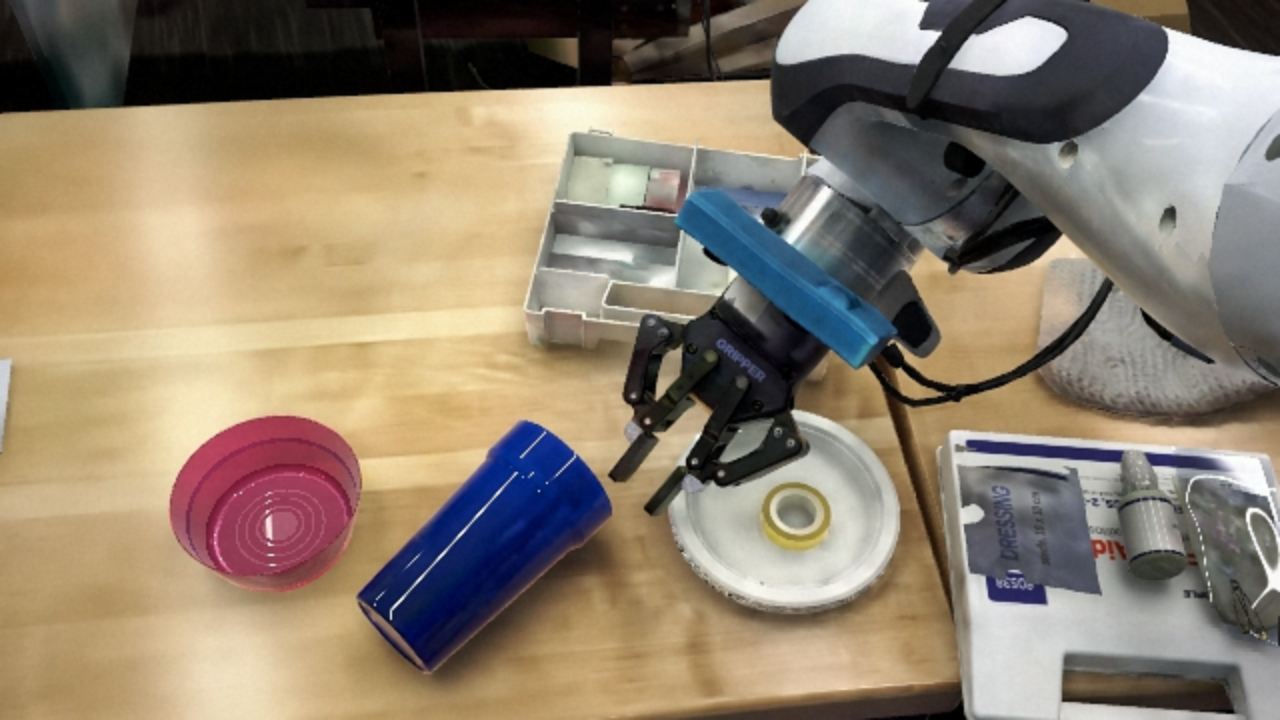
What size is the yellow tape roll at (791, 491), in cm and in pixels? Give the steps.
Physical span ~ 4.5 cm
Edge pixels: (762, 508), (829, 525)
Span in the image = sqrt((829 - 762)**2 + (525 - 508)**2) = 69 px
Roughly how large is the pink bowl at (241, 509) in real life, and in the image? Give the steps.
Physical span ~ 11.7 cm
Edge pixels: (170, 504), (358, 504)
Span in the image = 358 - 170 = 188 px
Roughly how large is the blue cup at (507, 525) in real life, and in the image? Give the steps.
Physical span ~ 16.1 cm
Edge pixels: (390, 643), (577, 456)
Span in the image = sqrt((577 - 390)**2 + (643 - 456)**2) = 264 px
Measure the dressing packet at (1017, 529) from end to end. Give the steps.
Physical span ~ 8.3 cm
Edge pixels: (964, 528), (1089, 531)
Span in the image = sqrt((1089 - 964)**2 + (531 - 528)**2) = 125 px
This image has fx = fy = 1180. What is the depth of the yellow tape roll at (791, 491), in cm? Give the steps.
Distance from the camera = focal length * physical span / span in the image = 1180 * 4.5 / 69 = 77.0 cm
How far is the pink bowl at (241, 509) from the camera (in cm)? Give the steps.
Distance from the camera = focal length * physical span / span in the image = 1180 * 11.7 / 188 = 73.4 cm
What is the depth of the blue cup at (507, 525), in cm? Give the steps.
Distance from the camera = focal length * physical span / span in the image = 1180 * 16.1 / 264 = 72.0 cm
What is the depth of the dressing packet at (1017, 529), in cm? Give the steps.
Distance from the camera = focal length * physical span / span in the image = 1180 * 8.3 / 125 = 78.4 cm
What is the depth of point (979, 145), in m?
0.47
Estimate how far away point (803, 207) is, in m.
0.70
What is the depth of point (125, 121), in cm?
103.4
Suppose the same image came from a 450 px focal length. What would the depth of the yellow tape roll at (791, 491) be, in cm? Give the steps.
Distance from the camera = focal length * physical span / span in the image = 450 * 4.5 / 69 = 29.3 cm
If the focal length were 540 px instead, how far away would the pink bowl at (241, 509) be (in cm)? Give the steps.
Distance from the camera = focal length * physical span / span in the image = 540 * 11.7 / 188 = 33.6 cm
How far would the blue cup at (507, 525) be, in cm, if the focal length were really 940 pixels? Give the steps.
Distance from the camera = focal length * physical span / span in the image = 940 * 16.1 / 264 = 57.3 cm
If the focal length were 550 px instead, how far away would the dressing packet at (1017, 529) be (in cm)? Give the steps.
Distance from the camera = focal length * physical span / span in the image = 550 * 8.3 / 125 = 36.5 cm
